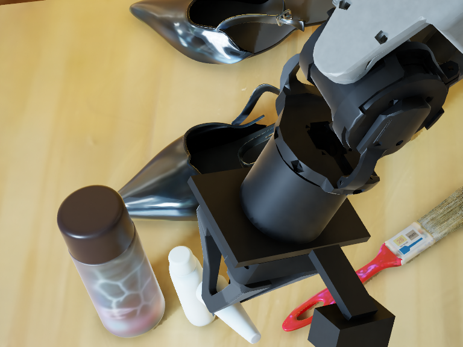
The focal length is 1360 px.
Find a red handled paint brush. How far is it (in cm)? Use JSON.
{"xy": [427, 234], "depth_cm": 99.9}
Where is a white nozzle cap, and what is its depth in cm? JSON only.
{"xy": [239, 315], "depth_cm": 87.9}
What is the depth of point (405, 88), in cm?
71.3
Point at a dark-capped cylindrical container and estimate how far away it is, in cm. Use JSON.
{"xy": [132, 309], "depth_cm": 97.5}
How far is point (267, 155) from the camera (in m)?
0.792
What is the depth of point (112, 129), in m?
1.147
